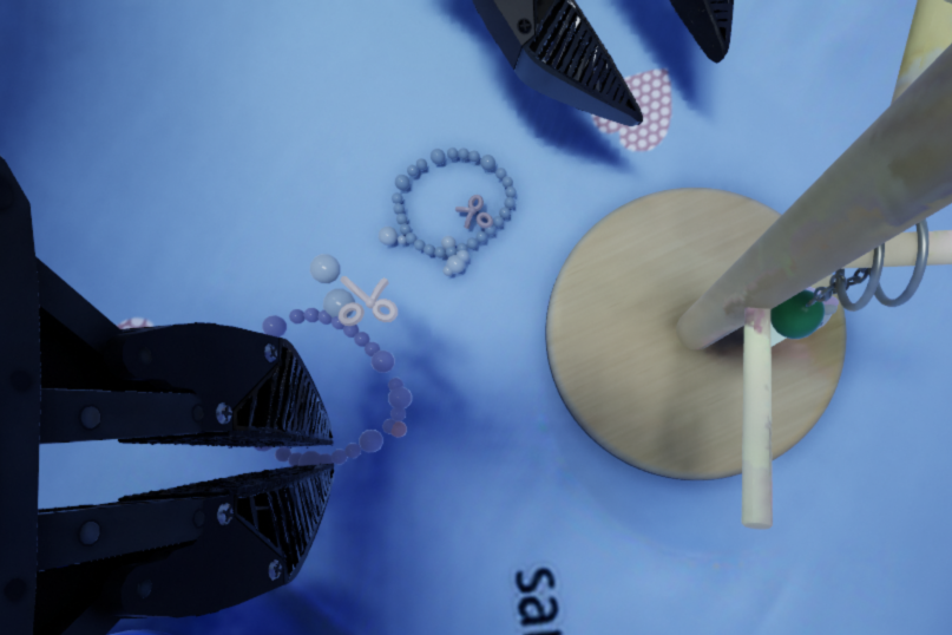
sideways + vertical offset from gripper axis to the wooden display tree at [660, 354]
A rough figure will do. The gripper should go 0.12 m right and 0.04 m up.
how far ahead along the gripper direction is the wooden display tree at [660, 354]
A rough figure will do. That'd be 0.08 m.
